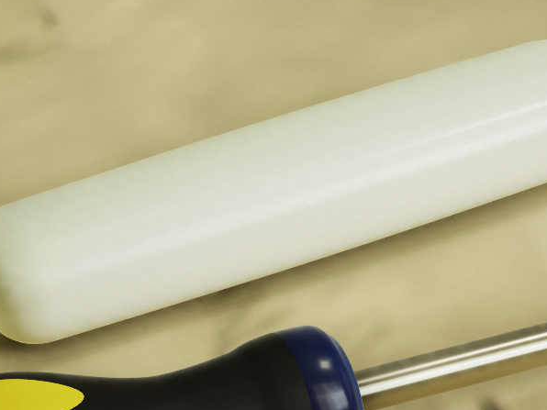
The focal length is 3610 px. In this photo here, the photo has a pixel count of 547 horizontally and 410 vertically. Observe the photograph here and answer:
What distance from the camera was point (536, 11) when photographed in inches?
24.96

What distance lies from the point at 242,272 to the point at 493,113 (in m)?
0.05

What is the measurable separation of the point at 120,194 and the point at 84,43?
0.10 metres

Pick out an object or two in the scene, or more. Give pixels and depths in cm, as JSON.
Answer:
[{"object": "white handled utensil", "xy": [528, 137], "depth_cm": 56.0}]

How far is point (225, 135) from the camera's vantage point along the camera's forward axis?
56.4cm

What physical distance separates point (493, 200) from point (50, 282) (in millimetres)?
74

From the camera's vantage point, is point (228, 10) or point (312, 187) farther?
point (228, 10)

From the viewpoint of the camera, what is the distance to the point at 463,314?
54.0cm

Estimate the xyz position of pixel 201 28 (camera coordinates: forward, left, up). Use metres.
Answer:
(0.647, 0.013, 0.032)

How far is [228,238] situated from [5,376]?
0.07m

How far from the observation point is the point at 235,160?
0.55 meters

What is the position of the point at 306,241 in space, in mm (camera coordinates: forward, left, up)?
(551, -5, -6)

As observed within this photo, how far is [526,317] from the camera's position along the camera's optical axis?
0.54m

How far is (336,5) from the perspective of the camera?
2.126 ft

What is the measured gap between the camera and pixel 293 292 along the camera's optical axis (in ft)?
1.82

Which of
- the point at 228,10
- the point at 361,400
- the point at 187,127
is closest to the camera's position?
the point at 361,400

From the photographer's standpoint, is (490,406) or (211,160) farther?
(211,160)

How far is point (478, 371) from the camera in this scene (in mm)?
504
